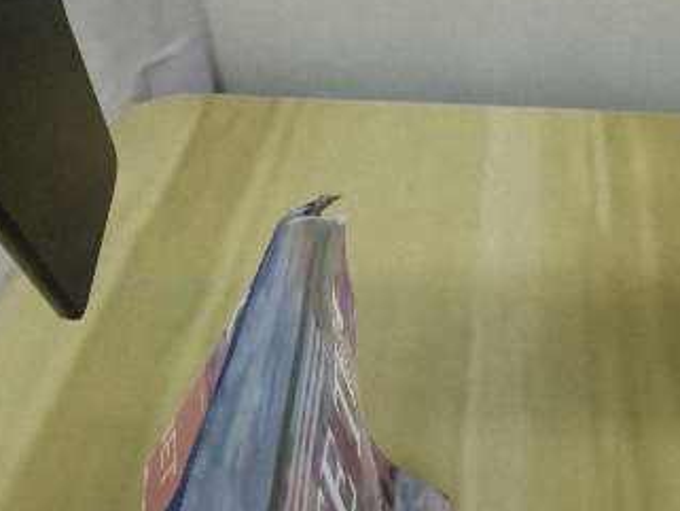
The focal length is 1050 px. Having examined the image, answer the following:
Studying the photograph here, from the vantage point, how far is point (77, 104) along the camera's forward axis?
0.349 ft

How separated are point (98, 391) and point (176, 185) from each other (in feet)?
0.439

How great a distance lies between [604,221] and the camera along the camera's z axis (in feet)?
1.424

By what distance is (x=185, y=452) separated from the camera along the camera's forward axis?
24.9 centimetres

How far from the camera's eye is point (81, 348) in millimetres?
376

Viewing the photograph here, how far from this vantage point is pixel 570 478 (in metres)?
0.319

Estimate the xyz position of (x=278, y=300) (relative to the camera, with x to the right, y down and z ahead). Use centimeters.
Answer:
(-1.0, 0.8, 17.6)

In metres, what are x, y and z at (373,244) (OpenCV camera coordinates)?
(0.014, -0.004, 0.425)

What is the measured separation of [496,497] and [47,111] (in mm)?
244

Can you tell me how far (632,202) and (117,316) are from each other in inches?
8.52

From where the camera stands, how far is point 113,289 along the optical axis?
0.404 m

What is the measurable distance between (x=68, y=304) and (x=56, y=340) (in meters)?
0.277

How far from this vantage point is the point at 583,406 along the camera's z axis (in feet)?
1.133

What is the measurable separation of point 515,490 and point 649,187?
0.188m

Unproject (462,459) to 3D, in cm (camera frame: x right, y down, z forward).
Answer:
(3.8, 6.4, 32.7)

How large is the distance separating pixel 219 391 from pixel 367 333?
23.1 centimetres

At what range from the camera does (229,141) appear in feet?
1.631

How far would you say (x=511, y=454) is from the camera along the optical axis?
1.076 ft
